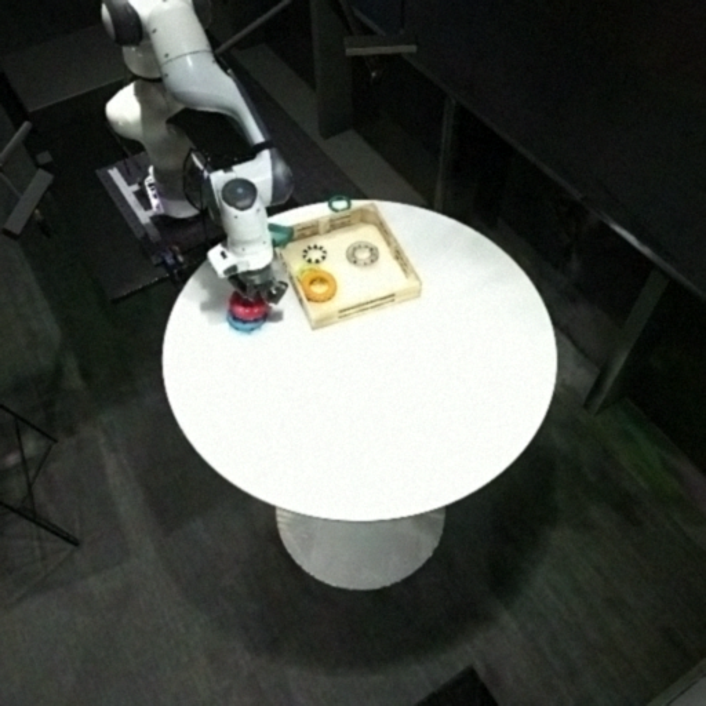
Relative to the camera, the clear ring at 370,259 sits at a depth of 170 cm.
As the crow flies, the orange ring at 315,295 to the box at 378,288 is 16 cm.
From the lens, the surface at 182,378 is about 153 cm away.
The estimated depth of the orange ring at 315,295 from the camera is 163 cm.
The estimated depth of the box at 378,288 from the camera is 168 cm.
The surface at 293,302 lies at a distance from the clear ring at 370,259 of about 22 cm.
